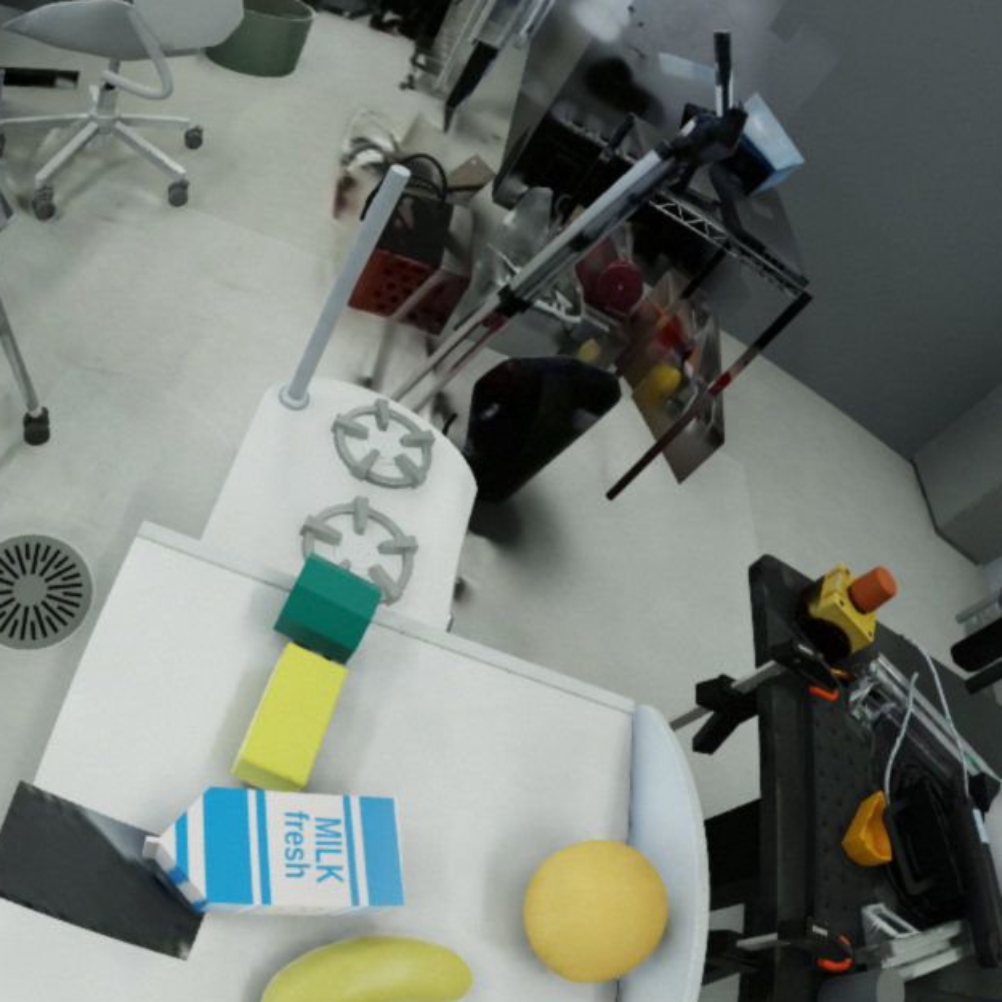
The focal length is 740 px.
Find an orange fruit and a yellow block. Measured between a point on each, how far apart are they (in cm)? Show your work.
Orange fruit: pixel (577, 921), depth ≈ 28.5 cm
Yellow block: pixel (278, 739), depth ≈ 29.3 cm
Gap across the image ≈ 14.5 cm
Depth gap = 29.3 - 28.5 = 0.8 cm
Distance = √(gap across the image² + depth gap²) = √(14.5² + 0.8²) = 14.5 cm
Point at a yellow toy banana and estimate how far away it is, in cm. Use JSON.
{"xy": [339, 978], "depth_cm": 25.4}
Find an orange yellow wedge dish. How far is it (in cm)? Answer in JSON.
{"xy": [860, 836], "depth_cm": 57.2}
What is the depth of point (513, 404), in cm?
133.7
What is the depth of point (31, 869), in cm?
24.9
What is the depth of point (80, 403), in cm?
130.1
